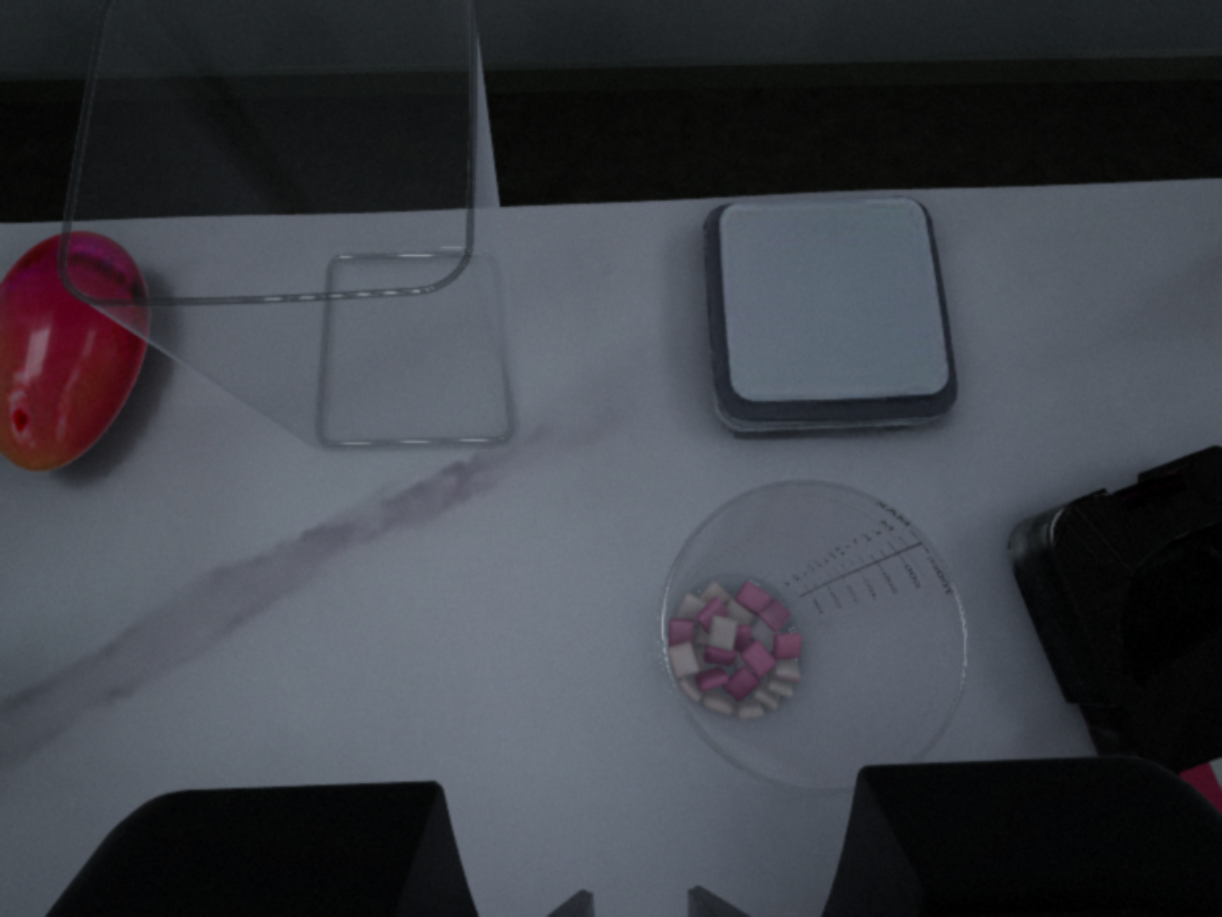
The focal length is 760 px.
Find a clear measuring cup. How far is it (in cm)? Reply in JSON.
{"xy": [840, 723], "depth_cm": 27.1}
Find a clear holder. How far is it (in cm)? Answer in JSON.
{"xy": [374, 220], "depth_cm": 38.8}
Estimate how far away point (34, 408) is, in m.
0.34
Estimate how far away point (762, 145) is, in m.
1.26
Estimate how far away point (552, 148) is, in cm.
125.7
